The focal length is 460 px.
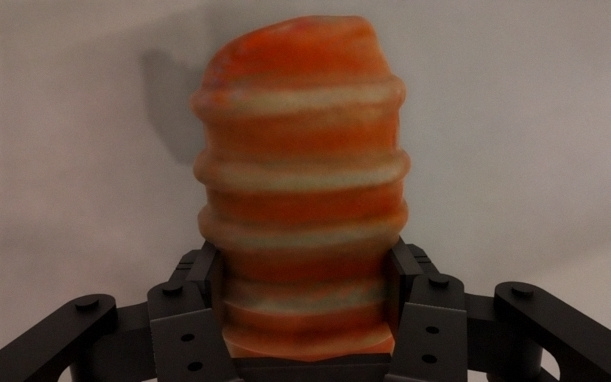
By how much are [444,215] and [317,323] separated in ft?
0.33

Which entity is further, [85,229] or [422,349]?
[85,229]

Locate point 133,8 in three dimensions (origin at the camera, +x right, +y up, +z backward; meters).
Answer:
(-0.069, 0.073, -0.184)

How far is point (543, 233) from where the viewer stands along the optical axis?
209 millimetres

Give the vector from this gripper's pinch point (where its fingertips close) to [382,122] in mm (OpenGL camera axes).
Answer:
(22, 44, 25)

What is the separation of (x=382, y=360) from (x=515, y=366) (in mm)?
40

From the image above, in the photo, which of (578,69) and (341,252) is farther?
(578,69)

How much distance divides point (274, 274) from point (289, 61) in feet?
0.19

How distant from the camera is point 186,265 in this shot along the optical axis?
5.45 inches

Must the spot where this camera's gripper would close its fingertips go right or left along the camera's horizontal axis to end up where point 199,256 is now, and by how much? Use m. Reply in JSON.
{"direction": "left", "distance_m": 0.030}

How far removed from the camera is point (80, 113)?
194mm

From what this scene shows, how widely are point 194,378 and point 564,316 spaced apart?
77 millimetres

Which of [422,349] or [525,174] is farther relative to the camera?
[525,174]

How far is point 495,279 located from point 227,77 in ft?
0.53

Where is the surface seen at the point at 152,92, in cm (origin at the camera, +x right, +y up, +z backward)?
(-6.4, 4.1, -19.3)

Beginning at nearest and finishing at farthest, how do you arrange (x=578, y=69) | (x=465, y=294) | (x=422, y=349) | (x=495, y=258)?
1. (x=422, y=349)
2. (x=465, y=294)
3. (x=578, y=69)
4. (x=495, y=258)

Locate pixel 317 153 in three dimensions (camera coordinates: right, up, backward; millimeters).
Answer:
(3, 10, -123)

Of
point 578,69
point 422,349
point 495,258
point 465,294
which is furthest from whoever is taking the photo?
point 495,258

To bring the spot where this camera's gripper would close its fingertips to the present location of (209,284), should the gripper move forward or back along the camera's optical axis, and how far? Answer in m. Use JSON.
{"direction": "back", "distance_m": 0.035}

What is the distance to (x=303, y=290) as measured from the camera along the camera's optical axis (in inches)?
5.07

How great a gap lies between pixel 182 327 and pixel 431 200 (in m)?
0.14

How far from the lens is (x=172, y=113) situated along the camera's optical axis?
19.5cm

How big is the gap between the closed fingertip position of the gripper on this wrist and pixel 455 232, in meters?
0.09

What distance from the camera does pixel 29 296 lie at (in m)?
0.21

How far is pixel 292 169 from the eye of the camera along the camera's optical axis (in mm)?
121

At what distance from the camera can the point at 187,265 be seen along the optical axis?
138 millimetres

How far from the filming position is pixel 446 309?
92 millimetres
